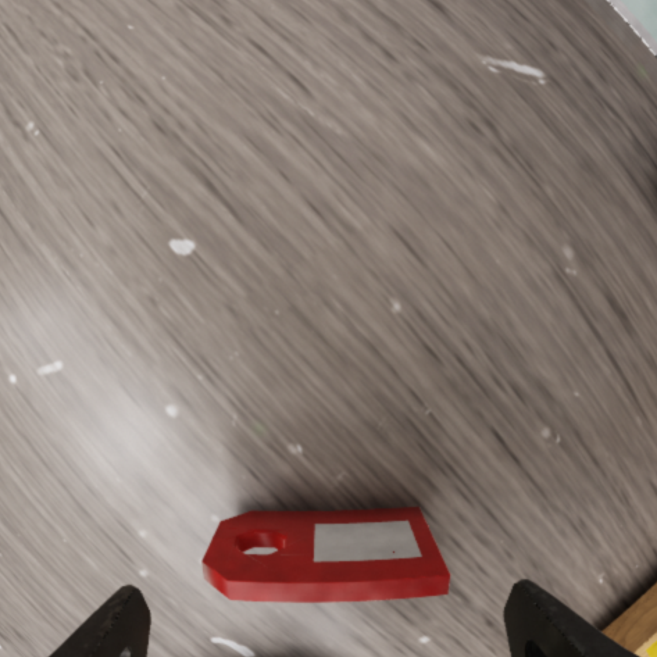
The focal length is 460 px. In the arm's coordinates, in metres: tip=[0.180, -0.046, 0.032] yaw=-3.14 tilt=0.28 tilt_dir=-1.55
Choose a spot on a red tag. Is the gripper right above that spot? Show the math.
Red tag: at (366, 541)
Where the gripper would land: (334, 528)
Gap right in the image ≈ 0.007 m
Gap up in the image ≈ 0.006 m (as if seen from straight overhead; perspective puts the point's pixel below the landing spot)
Image right, in the arm's axes = (cos(yaw), sin(yaw)) = (cos(-3.14), sin(-3.14)) = (-1.000, -0.002)
Image up, in the arm's axes = (-sin(yaw), cos(yaw)) = (0.002, -1.000)
Move = gap right * image right + gap up * image up = 0.007 * (-1.000, -0.002) + 0.006 * (0.002, -1.000) = (-0.007, -0.006) m
Target = tip + move = (0.180, -0.046) + (-0.007, -0.006) = (0.173, -0.052) m
Length of the move = sqrt((-0.007)^2 + (-0.006)^2) = 0.009 m
Lined up (within 0.02 m)? 0.009 < 0.02, so yes
